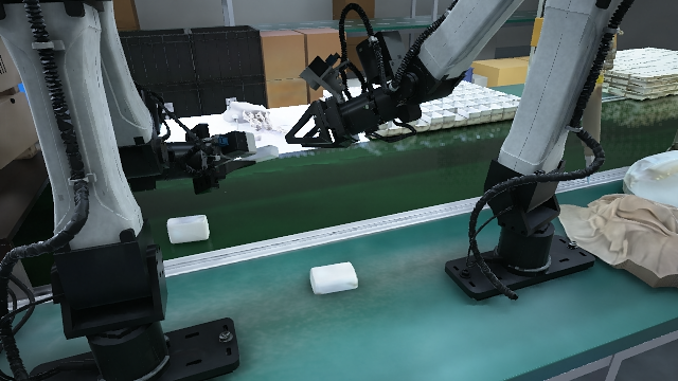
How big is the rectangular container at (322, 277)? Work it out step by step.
Actual span ≈ 6.0 cm
Opposite edges: (310, 282), (355, 274)
Apparent span = √((355 − 310)² + (282 − 274)²) = 46 px
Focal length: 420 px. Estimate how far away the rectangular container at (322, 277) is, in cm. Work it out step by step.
Distance from the camera = focal length × actual span ÷ apparent span = 420 × 6.0 ÷ 46 = 54.8 cm
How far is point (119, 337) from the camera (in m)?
0.38
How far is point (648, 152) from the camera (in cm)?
95.9
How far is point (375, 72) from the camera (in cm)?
63.9
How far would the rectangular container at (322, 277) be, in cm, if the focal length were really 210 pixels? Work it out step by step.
Distance from the camera = focal length × actual span ÷ apparent span = 210 × 6.0 ÷ 46 = 27.4 cm
